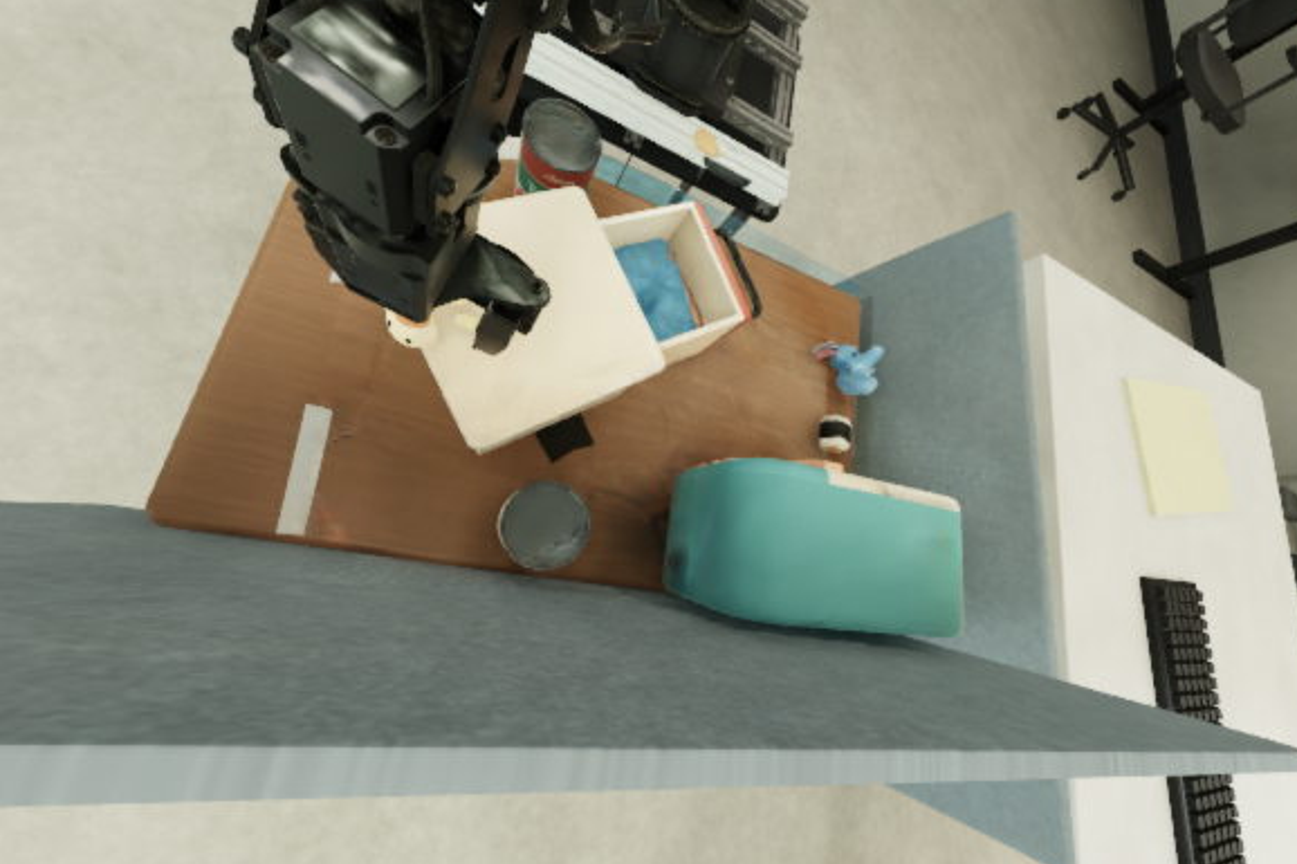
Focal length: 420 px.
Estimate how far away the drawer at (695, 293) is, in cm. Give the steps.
True size ≈ 12.2 cm
Opposite edges: (655, 208), (718, 340)
Size in the image = sqrt((718 - 655)^2 + (340 - 208)^2) = 146 px
Depth = focal length * true size / size in the image = 420 * 12.2 / 146 = 35.1 cm
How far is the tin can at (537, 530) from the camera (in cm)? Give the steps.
True size ≈ 6.4 cm
Opposite edges: (511, 557), (576, 492)
Size in the image = sqrt((576 - 511)^2 + (557 - 492)^2) = 92 px
Depth = focal length * true size / size in the image = 420 * 6.4 / 92 = 29.2 cm
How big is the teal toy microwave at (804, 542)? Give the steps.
True size ≈ 22.4 cm
Opposite edges: (668, 531), (962, 556)
Size in the image = sqrt((962 - 668)^2 + (556 - 531)^2) = 295 px
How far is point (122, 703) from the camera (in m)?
0.07
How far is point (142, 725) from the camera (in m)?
0.07
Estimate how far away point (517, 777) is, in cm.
8.3
